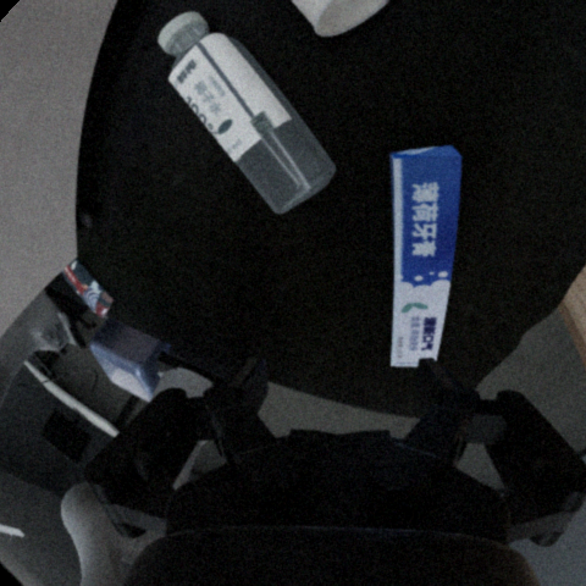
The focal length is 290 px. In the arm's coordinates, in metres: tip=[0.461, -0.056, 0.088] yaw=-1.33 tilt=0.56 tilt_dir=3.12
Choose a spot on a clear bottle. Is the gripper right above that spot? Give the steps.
Clear bottle: pixel (237, 104)
Spot straight below the gripper: (369, 232)
Error right in the picture: about -0.085 m
Error up in the picture: about 0.124 m
Picture right, in the arm's axes = (cos(yaw), sin(yaw)) = (cos(-1.33), sin(-1.33)) = (0.238, -0.971)
Picture up, in the arm's axes = (-sin(yaw), cos(yaw)) = (0.971, 0.238)
Move = error right * picture right + error up * picture up = -0.085 * (0.238, -0.971) + 0.124 * (0.971, 0.238) = (0.100, 0.112) m
Goal = tip + move = (0.461, -0.056) + (0.100, 0.112) = (0.561, 0.056) m
Distance to move = sqrt(0.100^2 + 0.112^2) = 0.150 m
Lined up (within 0.02 m)? 0.150 >= 0.02, so no
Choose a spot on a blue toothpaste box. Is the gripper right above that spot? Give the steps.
Blue toothpaste box: pixel (419, 280)
Spot straight below the gripper: (369, 232)
Error right in the picture: about 0.047 m
Error up in the picture: about -0.021 m
Picture right, in the arm's axes = (cos(yaw), sin(yaw)) = (cos(-1.33), sin(-1.33)) = (0.238, -0.971)
Picture up, in the arm's axes = (-sin(yaw), cos(yaw)) = (0.971, 0.238)
Move = error right * picture right + error up * picture up = 0.047 * (0.238, -0.971) + (-0.021) * (0.971, 0.238) = (-0.009, -0.051) m
Goal = tip + move = (0.461, -0.056) + (-0.009, -0.051) = (0.452, -0.107) m
Distance to move = sqrt((-0.009)^2 + (-0.051)^2) = 0.052 m
Lined up (within 0.02 m)? 0.052 >= 0.02, so no
